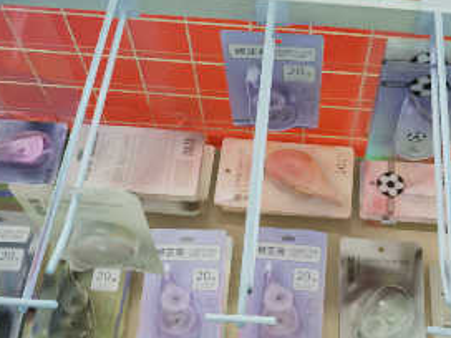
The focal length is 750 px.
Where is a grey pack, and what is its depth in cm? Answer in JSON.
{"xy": [378, 313], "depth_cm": 79.4}
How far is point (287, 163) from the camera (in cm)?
88.7
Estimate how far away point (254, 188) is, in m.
0.504
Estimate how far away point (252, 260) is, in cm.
51.3
